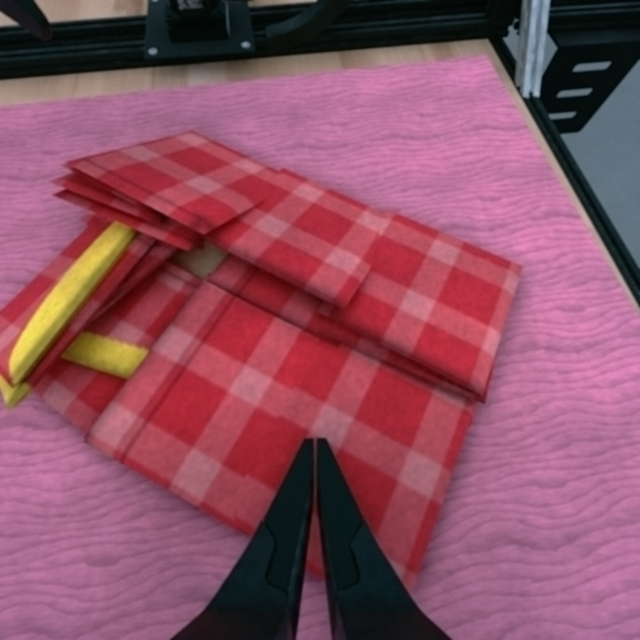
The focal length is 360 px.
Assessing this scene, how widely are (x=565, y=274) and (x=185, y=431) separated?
0.214 m

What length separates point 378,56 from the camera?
17.61 inches

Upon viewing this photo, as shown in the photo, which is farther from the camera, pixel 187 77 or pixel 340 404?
pixel 187 77

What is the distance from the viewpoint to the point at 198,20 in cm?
40.1

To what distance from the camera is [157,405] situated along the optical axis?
6.03 inches

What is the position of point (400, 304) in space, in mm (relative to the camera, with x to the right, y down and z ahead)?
(38, -7, 171)

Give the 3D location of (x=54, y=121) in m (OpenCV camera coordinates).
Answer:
(-0.185, -0.138, 0.254)

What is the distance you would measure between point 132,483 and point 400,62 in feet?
1.678

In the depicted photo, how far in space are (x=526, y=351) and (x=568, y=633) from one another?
11.5 cm

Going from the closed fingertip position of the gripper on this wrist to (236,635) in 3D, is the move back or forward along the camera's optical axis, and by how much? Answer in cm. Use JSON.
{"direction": "back", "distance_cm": 6.3}

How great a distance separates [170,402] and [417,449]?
0.345ft

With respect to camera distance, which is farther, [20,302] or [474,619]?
[20,302]

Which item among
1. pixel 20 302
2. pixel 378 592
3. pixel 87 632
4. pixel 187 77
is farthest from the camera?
pixel 187 77

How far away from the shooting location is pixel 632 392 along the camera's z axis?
17.8 cm

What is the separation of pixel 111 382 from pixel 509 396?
0.189m

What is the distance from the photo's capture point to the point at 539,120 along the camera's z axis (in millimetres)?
402

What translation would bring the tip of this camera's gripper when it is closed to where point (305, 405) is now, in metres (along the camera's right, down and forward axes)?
(-0.004, -0.008, 0.029)

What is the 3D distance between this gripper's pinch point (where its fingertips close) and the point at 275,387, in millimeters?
40

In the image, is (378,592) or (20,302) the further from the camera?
(20,302)

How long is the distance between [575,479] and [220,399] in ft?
0.527

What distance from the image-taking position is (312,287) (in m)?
0.160

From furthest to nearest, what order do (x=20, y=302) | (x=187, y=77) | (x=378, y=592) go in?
(x=187, y=77)
(x=20, y=302)
(x=378, y=592)

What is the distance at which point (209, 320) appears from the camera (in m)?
0.170

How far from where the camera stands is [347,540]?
87 mm

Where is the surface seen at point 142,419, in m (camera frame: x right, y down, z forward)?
(-0.074, 0.041, 0.151)

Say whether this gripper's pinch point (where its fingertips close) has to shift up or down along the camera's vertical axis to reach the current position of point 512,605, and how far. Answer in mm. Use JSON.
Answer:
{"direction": "down", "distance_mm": 68}

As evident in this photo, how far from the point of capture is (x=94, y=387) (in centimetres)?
16.8
